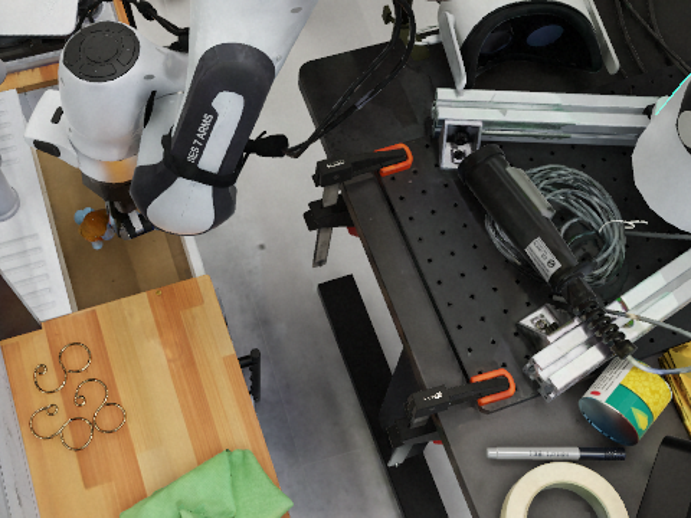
The masking tape roll @ column 595, row 484 lies at roughly 34.5 inches from the camera.
The segment joining the marker @ column 524, row 452 and the tin @ column 615, row 393 has a length of 3.9 inches.
In camera coordinates, the tin @ column 615, row 393 has a depth of 34.5 inches.
Seen from the camera, the marker @ column 524, row 452 lies at a depth of 35.3 inches.
The distance from the camera to pixel column 261, row 209 is 71.7 inches.
Pixel column 467, row 174 lies at roughly 38.8 inches from the camera.
